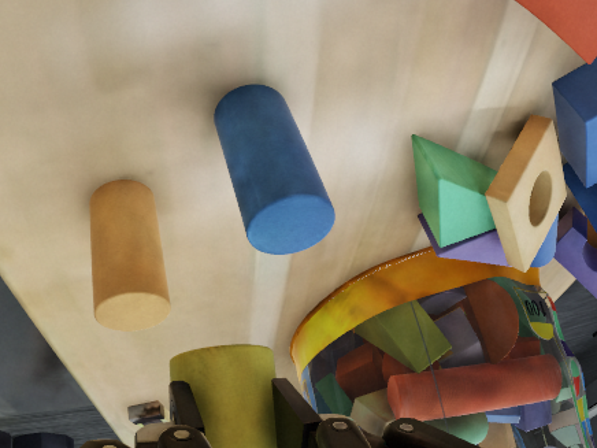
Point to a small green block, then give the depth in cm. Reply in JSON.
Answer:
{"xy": [459, 211], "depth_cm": 29.9}

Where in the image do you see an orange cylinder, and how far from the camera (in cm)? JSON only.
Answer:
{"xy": [136, 225], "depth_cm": 23.5}

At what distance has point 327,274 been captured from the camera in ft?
1.284

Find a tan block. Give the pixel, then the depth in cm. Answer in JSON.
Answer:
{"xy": [519, 228], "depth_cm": 29.3}

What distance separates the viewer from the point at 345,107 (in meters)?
0.262

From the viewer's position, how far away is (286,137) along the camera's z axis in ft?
0.689

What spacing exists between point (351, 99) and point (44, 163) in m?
0.165

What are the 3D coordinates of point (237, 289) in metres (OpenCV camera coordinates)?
(-0.047, 0.051, 0.373)

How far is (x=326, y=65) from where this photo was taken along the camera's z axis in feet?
0.776

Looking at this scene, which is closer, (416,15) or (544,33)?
(416,15)

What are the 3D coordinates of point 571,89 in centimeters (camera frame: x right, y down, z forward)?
(17.8, -9.0, 27.5)

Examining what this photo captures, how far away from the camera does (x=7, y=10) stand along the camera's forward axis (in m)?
0.160

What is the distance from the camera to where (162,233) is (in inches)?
11.72

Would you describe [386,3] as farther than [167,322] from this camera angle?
No

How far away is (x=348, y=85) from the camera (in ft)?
0.821

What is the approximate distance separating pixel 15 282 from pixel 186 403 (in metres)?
0.224

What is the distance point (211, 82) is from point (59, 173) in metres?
0.094

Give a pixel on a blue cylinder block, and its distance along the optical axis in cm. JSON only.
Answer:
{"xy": [256, 115], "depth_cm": 21.7}

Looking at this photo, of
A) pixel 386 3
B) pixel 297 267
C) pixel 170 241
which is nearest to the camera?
pixel 386 3

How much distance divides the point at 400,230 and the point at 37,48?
277mm

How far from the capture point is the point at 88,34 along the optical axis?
7.25 inches
